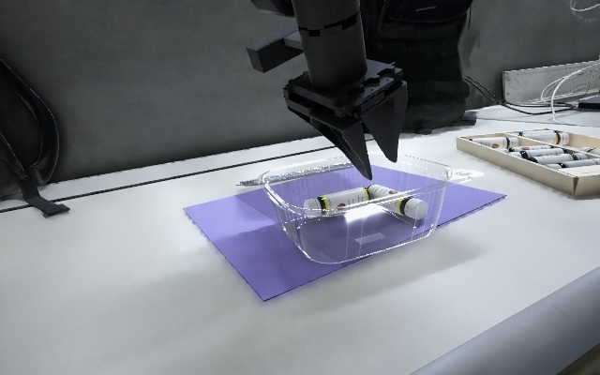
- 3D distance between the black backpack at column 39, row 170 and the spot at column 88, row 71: 21.9 cm
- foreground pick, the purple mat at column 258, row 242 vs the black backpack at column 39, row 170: The purple mat
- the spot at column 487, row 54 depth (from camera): 118.9 cm
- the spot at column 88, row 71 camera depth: 69.1 cm
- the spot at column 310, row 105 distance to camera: 33.8 cm
